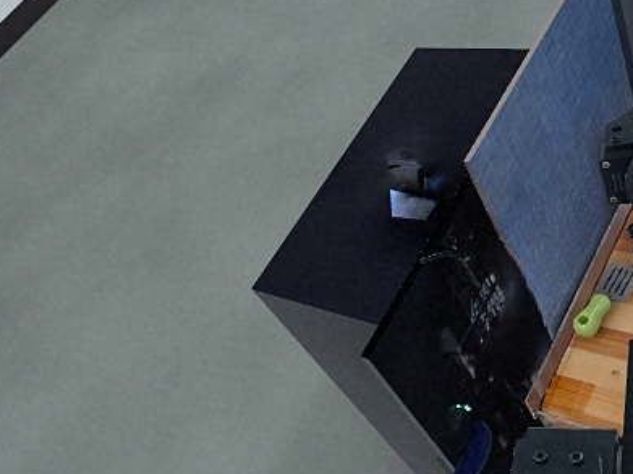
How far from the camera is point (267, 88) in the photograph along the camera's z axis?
91.55 inches

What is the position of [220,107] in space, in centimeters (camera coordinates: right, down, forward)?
(-28.2, -38.5, 237.6)

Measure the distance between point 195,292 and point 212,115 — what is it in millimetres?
689

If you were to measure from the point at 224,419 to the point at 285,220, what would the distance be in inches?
20.57

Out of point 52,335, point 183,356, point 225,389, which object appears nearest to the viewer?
point 225,389

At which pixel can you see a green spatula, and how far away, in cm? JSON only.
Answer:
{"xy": [594, 313], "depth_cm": 72.1}

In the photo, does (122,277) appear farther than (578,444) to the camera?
Yes

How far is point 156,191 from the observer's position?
2241mm

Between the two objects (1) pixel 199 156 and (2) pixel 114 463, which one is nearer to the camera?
(2) pixel 114 463

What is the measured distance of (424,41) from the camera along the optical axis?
211.2cm

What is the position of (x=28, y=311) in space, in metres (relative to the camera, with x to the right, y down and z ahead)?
(-0.761, 0.198, 2.149)

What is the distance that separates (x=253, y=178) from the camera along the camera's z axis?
2068 mm

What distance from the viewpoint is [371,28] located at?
2278 mm

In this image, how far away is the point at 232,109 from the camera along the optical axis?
234.0 cm

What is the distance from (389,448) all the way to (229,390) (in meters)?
0.409

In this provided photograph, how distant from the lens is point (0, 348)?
6.880 feet

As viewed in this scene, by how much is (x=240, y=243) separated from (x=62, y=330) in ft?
1.685

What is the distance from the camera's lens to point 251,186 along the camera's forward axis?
6.720ft
